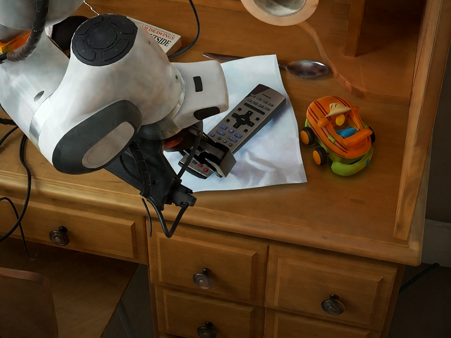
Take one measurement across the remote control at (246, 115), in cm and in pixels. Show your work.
True span: about 5.3 cm
Edge pixels: (236, 105), (259, 130)
Span in pixels = sqrt((259 - 236)^2 + (130 - 105)^2) = 34 px
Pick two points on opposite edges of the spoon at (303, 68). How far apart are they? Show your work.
True span: about 6.8 cm
Edge pixels: (285, 68), (329, 68)
Span in pixels = 329 - 285 = 44 px
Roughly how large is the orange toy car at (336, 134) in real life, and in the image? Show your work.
True span: about 12.1 cm
Edge pixels: (316, 99), (358, 170)
Span in pixels = sqrt((358 - 316)^2 + (170 - 99)^2) = 82 px
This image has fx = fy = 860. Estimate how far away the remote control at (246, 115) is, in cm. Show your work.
Distance from the camera = focal length * true span / span in pixels = 860 * 5.3 / 34 = 134.1 cm
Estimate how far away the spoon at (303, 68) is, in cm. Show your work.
Distance from the camera = focal length * true span / span in pixels = 860 * 6.8 / 44 = 132.9 cm
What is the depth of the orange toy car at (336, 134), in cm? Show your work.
Distance from the camera = focal length * true span / span in pixels = 860 * 12.1 / 82 = 126.9 cm
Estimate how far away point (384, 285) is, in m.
1.171
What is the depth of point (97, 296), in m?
1.515
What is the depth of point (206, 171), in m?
1.196
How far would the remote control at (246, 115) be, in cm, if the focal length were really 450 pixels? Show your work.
Distance from the camera = focal length * true span / span in pixels = 450 * 5.3 / 34 = 70.1 cm
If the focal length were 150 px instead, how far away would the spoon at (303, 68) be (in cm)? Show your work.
Distance from the camera = focal length * true span / span in pixels = 150 * 6.8 / 44 = 23.2 cm
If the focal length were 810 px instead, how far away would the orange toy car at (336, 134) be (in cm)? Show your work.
Distance from the camera = focal length * true span / span in pixels = 810 * 12.1 / 82 = 119.5 cm
